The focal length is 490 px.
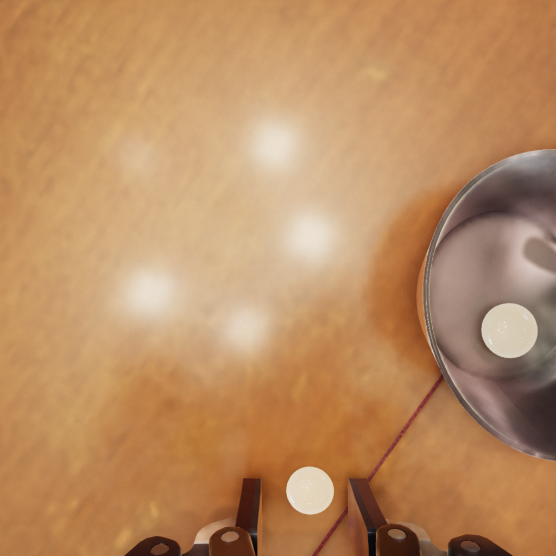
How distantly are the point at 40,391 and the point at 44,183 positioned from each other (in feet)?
0.259

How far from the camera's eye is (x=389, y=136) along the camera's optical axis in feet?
0.609

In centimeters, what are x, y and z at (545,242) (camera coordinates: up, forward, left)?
(1.3, 18.5, -10.2)

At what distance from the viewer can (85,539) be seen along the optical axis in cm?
18.9

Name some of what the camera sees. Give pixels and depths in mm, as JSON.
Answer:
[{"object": "small white disc", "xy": [304, 482], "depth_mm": 182}]

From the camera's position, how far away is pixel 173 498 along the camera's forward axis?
7.45 inches

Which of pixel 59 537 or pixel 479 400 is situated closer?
pixel 479 400

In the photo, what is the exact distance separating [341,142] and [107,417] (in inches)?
5.43

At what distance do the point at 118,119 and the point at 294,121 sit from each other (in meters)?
0.066

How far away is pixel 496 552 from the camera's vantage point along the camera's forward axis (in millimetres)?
130

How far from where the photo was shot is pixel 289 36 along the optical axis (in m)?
0.183

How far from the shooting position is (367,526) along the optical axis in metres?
0.148

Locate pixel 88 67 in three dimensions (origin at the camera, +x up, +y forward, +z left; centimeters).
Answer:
(7.9, 18.2, 7.1)

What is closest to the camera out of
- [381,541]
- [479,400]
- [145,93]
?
[381,541]

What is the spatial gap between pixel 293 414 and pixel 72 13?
17.2cm

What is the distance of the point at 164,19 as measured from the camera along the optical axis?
182 mm

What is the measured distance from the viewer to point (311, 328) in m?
0.188

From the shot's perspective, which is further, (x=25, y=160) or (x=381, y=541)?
(x=25, y=160)
